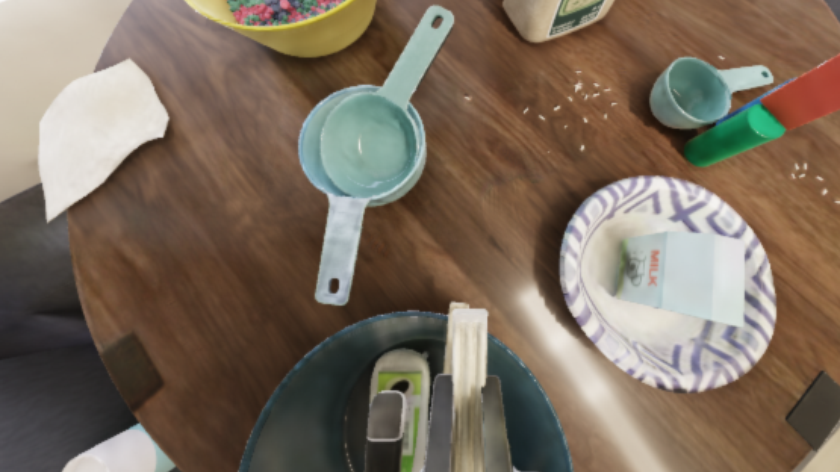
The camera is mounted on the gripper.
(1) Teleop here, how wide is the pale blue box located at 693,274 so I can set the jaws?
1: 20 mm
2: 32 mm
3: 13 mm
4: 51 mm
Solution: 4
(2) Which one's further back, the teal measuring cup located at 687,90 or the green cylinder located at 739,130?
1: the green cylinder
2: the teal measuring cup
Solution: 2
